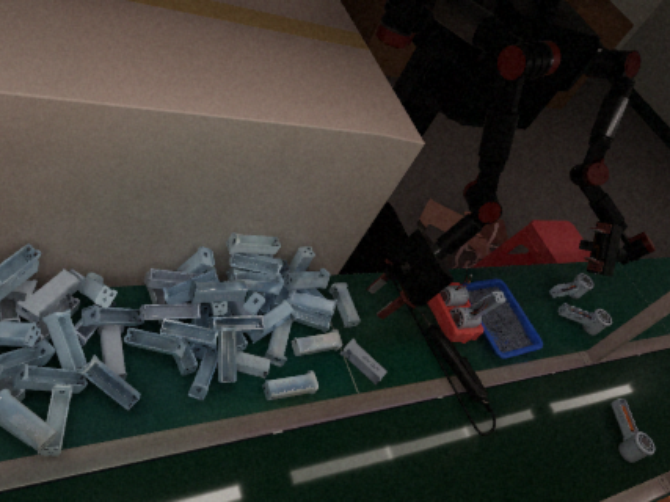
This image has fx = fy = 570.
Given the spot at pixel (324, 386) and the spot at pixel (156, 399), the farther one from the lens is the spot at pixel (324, 386).
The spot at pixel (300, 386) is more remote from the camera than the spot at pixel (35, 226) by 16.4 cm.
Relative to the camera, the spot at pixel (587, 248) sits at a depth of 153.0 cm.
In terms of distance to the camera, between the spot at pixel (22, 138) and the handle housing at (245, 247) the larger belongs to the handle housing at (245, 247).
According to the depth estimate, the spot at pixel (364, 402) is 116.9 cm from the camera.
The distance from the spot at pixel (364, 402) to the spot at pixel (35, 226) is 68.3 cm.
